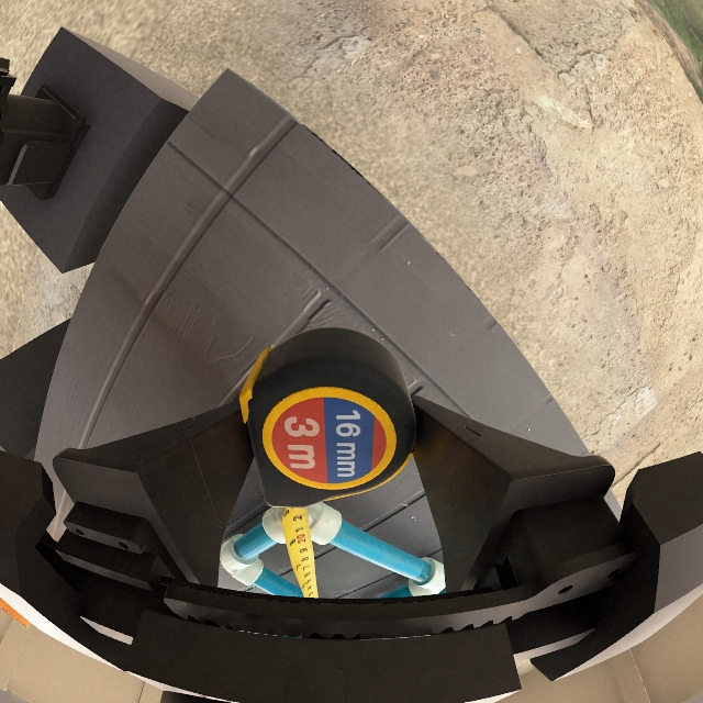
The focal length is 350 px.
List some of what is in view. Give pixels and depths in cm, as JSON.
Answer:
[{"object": "tape measure", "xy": [313, 443], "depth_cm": 10.5}]

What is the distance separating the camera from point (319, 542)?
0.747ft

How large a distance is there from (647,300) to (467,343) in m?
1.17

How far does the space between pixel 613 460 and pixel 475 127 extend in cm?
143.9

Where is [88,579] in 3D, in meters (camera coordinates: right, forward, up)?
(-0.060, 0.051, -0.052)

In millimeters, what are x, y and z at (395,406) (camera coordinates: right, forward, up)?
(13, 100, -16)

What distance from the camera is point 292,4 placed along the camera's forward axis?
0.56m

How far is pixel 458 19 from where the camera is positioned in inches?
22.42

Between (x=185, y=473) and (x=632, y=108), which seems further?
(x=632, y=108)

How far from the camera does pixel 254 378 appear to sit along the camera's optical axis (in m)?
0.10

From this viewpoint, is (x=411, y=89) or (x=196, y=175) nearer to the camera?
(x=196, y=175)

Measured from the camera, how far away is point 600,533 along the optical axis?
0.160 feet

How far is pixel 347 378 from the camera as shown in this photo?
3.78 inches

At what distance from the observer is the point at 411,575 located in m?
0.26

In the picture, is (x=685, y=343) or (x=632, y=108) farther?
(x=685, y=343)

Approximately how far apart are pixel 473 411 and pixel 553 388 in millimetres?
1008

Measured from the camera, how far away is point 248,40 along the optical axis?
24.09 inches

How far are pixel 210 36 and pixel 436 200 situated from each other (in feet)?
2.54
